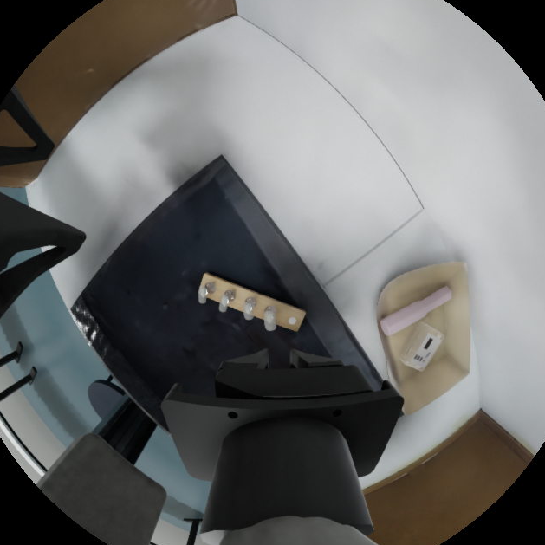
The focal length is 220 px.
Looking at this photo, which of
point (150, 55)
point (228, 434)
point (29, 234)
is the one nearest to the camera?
point (29, 234)

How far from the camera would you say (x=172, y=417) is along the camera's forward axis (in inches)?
2.83

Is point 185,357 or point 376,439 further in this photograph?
point 185,357

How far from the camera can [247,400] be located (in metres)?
0.07

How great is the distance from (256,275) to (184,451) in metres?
0.18

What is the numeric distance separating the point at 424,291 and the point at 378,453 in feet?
0.71

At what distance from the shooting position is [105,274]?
0.23m

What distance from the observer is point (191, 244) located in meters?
0.23

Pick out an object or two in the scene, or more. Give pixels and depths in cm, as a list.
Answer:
- wooden strip (288, 314): 22.6 cm
- clear plastic box (415, 353): 21.7 cm

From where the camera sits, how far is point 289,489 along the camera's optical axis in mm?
39

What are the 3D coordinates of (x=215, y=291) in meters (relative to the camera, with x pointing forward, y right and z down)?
(0.223, -0.059, 0.020)

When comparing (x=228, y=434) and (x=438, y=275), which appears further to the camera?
(x=438, y=275)

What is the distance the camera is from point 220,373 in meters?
0.09

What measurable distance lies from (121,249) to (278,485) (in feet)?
0.91

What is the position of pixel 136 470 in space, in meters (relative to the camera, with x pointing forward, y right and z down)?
(0.195, -0.210, 0.305)

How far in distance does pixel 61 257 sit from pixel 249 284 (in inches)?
6.95

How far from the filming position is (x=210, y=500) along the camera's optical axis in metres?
0.04

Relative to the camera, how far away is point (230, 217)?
221 millimetres
